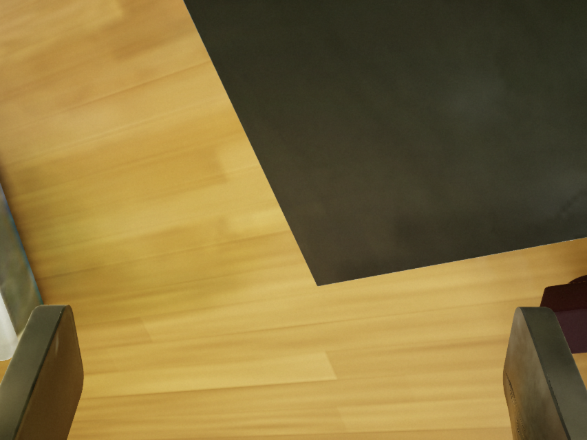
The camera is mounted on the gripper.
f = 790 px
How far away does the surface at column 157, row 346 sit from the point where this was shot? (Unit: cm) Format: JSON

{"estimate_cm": 147.5}

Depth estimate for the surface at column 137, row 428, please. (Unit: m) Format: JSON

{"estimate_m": 1.619}

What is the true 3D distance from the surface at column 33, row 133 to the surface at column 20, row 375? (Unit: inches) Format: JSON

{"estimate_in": 50.6}

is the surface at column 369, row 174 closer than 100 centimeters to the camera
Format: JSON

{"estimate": true}

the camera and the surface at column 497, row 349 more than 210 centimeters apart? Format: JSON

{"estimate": false}

